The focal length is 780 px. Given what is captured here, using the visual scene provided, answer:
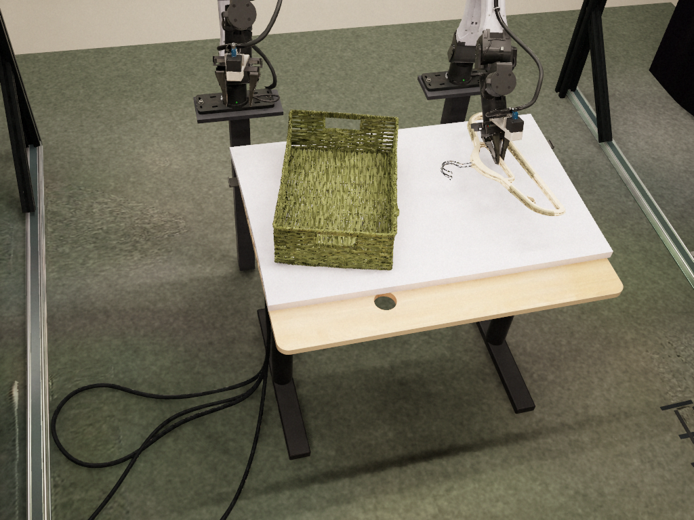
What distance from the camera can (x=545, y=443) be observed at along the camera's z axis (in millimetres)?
2173

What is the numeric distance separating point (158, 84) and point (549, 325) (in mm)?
1814

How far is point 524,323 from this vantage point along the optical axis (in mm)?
2447

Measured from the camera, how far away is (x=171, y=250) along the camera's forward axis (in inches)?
100.69

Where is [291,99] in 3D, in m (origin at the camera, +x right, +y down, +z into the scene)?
(-0.225, -0.646, 3.122)

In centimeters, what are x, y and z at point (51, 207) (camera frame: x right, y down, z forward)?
(-101.0, -18.0, 265.3)

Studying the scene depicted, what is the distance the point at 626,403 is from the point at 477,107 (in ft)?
4.581

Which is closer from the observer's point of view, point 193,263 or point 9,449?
point 9,449

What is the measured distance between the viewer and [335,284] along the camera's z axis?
5.480ft

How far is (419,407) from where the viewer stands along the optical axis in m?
2.224

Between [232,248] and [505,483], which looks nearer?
[505,483]

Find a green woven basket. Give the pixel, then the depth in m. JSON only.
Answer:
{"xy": [321, 160], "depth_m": 1.908}

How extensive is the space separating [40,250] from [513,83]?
1598mm

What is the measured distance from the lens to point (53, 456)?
6.757ft

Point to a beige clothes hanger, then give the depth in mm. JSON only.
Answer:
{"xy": [542, 183], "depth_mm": 1750}

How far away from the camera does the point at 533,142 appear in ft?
6.615

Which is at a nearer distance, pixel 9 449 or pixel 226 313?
pixel 9 449

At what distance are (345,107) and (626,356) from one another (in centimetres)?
145.0

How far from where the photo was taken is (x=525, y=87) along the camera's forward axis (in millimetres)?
3276
